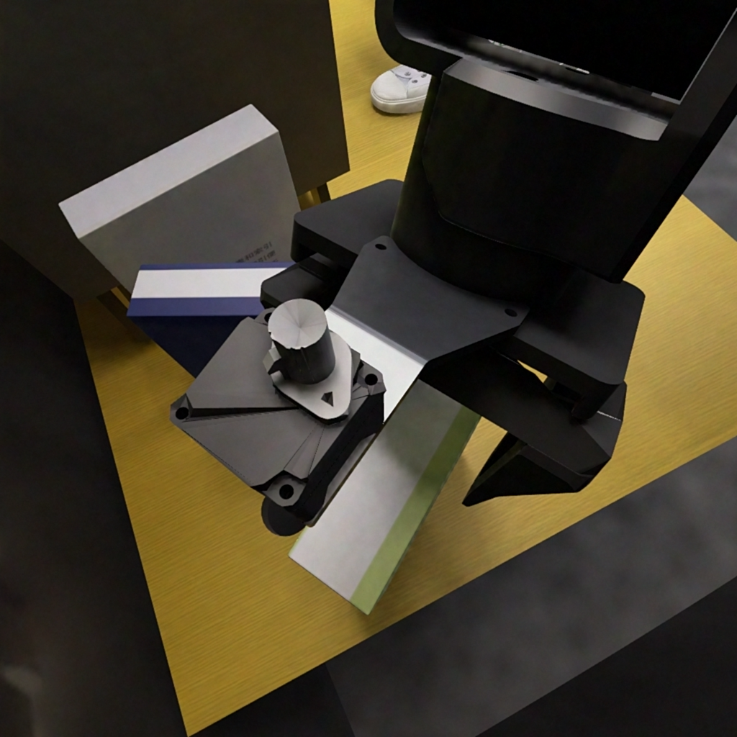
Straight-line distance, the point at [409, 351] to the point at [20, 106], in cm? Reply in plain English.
That's roughly 34.9 cm.
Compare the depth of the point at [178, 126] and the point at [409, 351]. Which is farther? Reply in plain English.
The point at [178, 126] is further away.
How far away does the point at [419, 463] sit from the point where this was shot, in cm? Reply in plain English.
It's roughly 19.5 cm from the lens.
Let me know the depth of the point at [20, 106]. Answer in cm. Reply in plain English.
The point at [20, 106] sits about 28.6 cm away.
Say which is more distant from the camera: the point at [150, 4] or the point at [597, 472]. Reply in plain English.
The farther one is the point at [150, 4].
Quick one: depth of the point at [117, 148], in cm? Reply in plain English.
Close to 33.7 cm.
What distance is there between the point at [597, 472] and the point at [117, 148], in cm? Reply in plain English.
It's about 38.9 cm.
